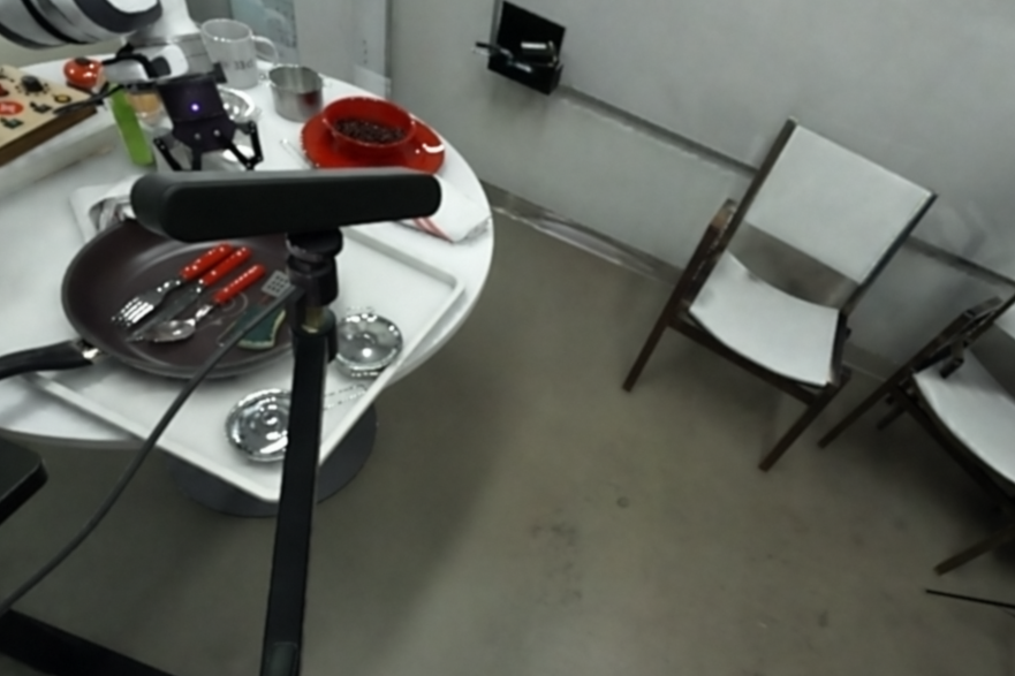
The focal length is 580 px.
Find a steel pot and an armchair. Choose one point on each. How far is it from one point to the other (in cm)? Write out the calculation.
Steel pot: pixel (304, 88), depth ≈ 115.3 cm
Armchair: pixel (865, 207), depth ≈ 167.1 cm
Gap in the image plane ≈ 136.2 cm
Depth gap = 167.1 − 115.3 = 51.8 cm
Total distance = √(gap in the image plane² + depth gap²) = √(136.2² + 51.8²) = 145.7 cm
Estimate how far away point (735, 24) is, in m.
1.573
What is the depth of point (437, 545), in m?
1.424
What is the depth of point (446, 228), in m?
1.008
